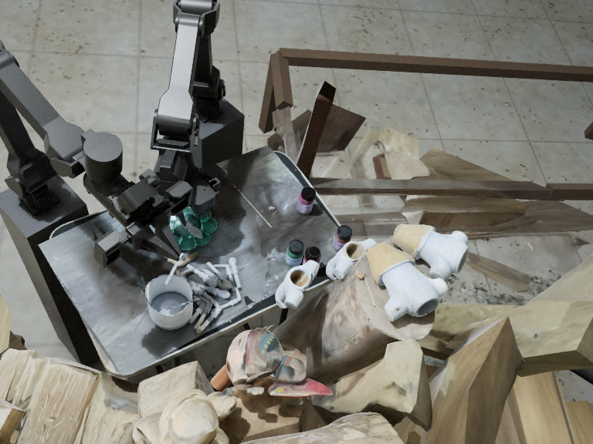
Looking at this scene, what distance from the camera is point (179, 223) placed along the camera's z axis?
1.287 metres

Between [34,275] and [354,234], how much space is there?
44.40 inches

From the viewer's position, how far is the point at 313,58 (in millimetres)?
2097

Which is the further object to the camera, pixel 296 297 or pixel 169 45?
pixel 169 45

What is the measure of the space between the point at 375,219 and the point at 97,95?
1.212 metres

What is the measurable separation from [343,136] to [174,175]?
4.649ft

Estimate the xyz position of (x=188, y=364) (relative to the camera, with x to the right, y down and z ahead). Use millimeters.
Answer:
(-188, 249, 1032)

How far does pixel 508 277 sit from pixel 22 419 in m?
1.736

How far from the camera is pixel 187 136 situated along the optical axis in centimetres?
106.8

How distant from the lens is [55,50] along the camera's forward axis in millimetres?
2459

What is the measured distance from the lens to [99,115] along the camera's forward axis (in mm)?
2317

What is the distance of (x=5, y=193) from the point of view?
128.4cm

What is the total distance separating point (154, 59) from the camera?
252.5cm

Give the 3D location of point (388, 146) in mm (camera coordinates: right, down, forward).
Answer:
(345, -284, 2208)

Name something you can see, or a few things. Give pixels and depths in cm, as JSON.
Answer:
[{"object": "white puppet torso", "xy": [295, 286], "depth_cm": 111.0}]

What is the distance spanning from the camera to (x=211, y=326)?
1.153 m

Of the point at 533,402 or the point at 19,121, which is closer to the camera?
the point at 19,121
